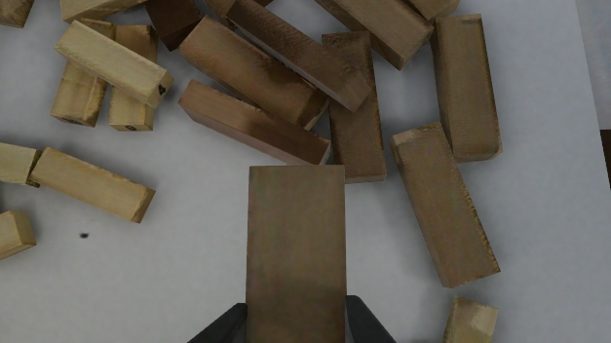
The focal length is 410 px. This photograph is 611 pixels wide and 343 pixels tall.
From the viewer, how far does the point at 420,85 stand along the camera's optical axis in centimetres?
19.9

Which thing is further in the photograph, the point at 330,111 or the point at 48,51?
the point at 48,51

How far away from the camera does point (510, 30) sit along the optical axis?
0.203 metres

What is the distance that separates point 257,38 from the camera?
180 mm

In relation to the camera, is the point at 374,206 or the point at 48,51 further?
the point at 48,51

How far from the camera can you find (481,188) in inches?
7.29

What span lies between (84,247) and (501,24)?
8.95 inches

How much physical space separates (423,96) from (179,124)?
0.118 metres

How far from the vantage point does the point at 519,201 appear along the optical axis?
7.20 inches

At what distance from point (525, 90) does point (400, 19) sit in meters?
0.070

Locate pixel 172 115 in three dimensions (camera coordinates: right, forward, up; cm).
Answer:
(-6.4, 20.2, 2.7)

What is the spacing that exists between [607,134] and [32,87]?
2.818 feet

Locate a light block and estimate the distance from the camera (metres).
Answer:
(468, 330), 0.162 metres

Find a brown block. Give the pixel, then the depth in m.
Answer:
(277, 298), 0.089 m

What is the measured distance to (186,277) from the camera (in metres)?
0.184

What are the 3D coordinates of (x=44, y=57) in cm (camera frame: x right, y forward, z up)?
(-12.9, 21.3, 5.6)

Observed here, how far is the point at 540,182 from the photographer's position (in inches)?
7.26

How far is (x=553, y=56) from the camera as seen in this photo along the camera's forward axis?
0.653ft
